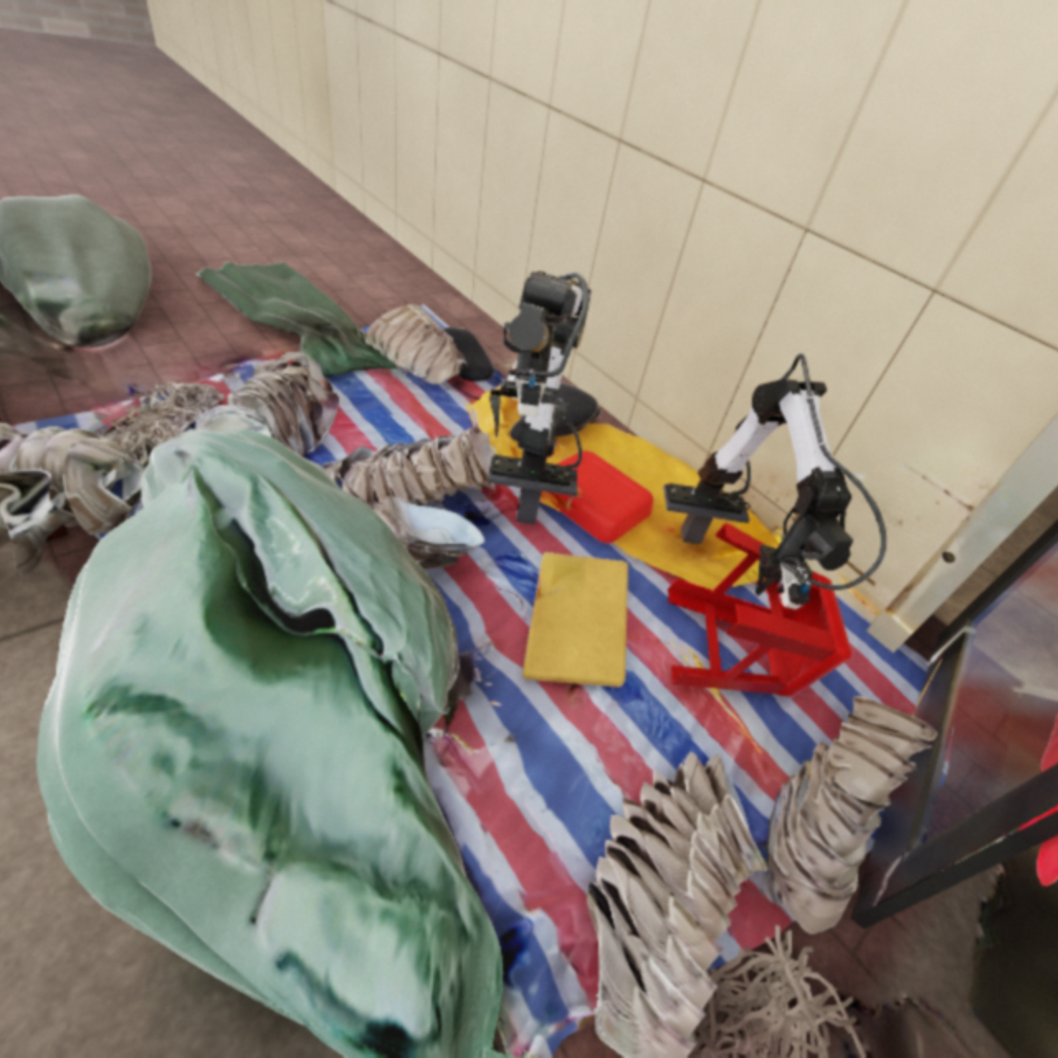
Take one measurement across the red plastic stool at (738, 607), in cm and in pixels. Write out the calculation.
Real span ≈ 38.9 cm
Edge pixels: (667, 600), (842, 619)
Apparent span = √((842 - 667)² + (619 - 600)²) = 176 px
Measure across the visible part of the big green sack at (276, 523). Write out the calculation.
Real span ≈ 64.4 cm
Edge pixels: (177, 436), (454, 680)
Apparent span = √((454 - 177)² + (680 - 436)²) = 369 px
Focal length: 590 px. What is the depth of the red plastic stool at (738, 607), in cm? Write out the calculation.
Distance from the camera = focal length · real span / apparent span = 590 · 38.9 / 176 = 130.4 cm
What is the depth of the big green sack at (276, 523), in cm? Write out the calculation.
Distance from the camera = focal length · real span / apparent span = 590 · 64.4 / 369 = 103.0 cm
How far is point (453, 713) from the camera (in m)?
1.152
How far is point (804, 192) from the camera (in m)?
1.343
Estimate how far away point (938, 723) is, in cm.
120.2
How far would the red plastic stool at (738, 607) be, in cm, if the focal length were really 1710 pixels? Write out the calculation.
Distance from the camera = focal length · real span / apparent span = 1710 · 38.9 / 176 = 377.9 cm
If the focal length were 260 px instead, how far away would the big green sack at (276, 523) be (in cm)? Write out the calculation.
Distance from the camera = focal length · real span / apparent span = 260 · 64.4 / 369 = 45.4 cm
